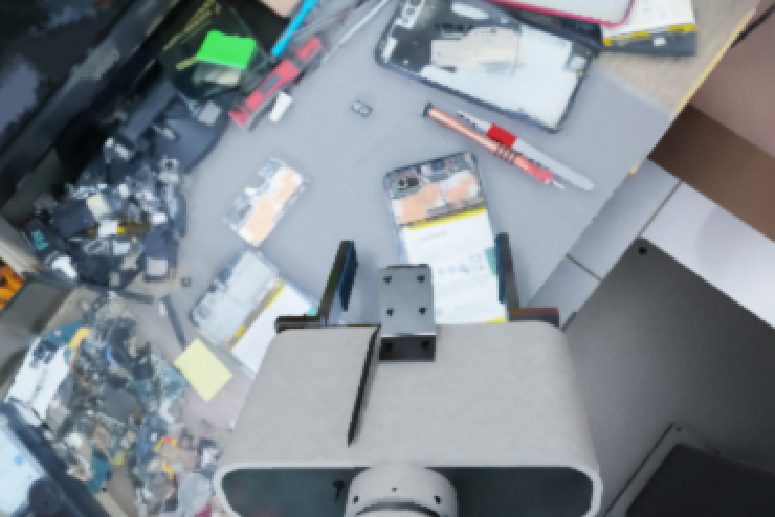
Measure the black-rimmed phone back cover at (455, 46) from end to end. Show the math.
Physical size ≈ 15.9 cm
Edges: (389, 20), (577, 94)
Size in the image = √((577 - 389)² + (94 - 20)²) = 202 px
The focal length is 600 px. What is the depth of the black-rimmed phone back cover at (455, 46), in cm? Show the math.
Distance = focal length · physical size / size in the image = 600 · 15.9 / 202 = 47.2 cm
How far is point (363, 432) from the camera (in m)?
0.256
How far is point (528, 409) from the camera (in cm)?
25.8
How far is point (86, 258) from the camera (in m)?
0.464
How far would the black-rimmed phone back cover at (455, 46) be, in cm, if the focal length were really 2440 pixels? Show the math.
Distance = focal length · physical size / size in the image = 2440 · 15.9 / 202 = 192.1 cm
